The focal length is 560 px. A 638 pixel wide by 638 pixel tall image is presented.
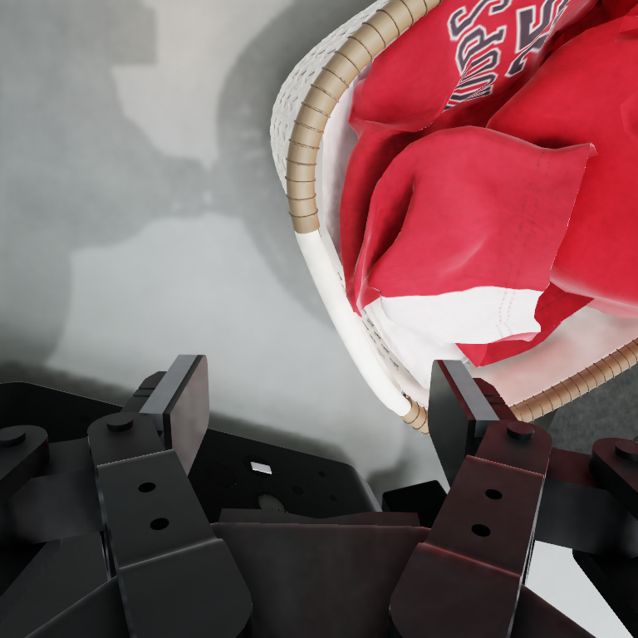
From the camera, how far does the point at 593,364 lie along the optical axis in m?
0.322

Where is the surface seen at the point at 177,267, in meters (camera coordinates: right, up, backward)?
(-0.095, 0.034, -0.376)

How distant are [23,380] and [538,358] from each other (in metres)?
0.338

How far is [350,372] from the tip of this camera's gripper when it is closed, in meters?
0.305

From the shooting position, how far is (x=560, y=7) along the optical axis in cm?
21.8

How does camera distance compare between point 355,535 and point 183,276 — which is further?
point 183,276

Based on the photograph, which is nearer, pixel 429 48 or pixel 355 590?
pixel 355 590

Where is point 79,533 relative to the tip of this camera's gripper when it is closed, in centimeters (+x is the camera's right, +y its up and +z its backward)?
(-4.6, -2.1, 4.7)

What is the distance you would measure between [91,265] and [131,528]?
31.7 centimetres

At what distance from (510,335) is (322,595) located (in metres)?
0.235

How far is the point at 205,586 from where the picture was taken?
0.199 feet

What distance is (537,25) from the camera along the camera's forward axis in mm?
215

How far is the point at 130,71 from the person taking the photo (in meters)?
0.317

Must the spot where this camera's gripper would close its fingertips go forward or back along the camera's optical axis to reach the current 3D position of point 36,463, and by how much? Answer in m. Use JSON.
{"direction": "back", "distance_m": 0.053}

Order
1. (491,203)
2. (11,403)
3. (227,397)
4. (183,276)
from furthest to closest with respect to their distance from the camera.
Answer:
(227,397) → (183,276) → (11,403) → (491,203)

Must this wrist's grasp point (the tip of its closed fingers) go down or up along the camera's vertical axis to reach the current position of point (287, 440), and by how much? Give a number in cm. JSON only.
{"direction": "down", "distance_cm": 8.3}

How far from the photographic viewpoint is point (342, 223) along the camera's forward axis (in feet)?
0.854

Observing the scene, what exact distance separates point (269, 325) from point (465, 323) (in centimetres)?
18.0

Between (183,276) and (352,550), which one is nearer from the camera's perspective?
(352,550)

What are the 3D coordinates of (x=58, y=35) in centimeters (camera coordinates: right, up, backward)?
(-14.0, 15.3, -30.0)

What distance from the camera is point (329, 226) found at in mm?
279

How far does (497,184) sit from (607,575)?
0.495 feet

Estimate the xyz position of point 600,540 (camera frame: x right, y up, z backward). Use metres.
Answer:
(0.052, -0.041, -0.104)

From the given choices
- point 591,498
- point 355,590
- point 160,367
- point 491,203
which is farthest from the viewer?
point 160,367

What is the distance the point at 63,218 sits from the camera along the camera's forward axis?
0.342 meters

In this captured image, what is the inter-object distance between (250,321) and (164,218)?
0.318 ft

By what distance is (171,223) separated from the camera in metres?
0.362
